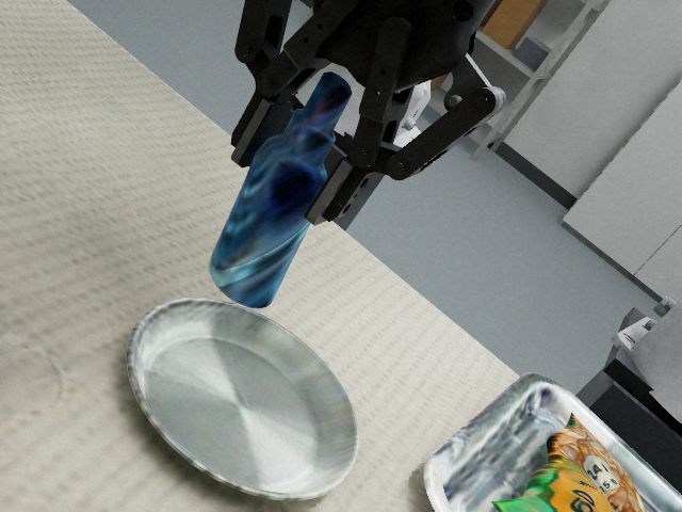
Is the blue bottle at (270, 202) nearer to the camera than point (601, 446), or the other way round?
Answer: The blue bottle at (270, 202).
Estimate depth: the round plate at (256, 378). Measure in cm. Round it. Write numbers in words.
Answer: Forty-six centimetres.
Which is at a greater distance from the camera, point (680, 511) or point (262, 488)?
Answer: Point (680, 511).
From where this photo was taken, how far away is point (153, 352), in cm? Round it. Write numbers in words.
Answer: Forty-three centimetres.
Give the depth of point (455, 138) relative to the camera. Measure in cm. Round it. Write numbers in words.
Answer: Thirty-three centimetres.
What's the distance to point (276, 361) from the camera position, in cm? Round it. Write numbers in words.
Answer: Forty-eight centimetres.
How far away does point (247, 380) sit from the point where this was shot, in cm? Round it. Write numbers in words.
Answer: Forty-five centimetres.
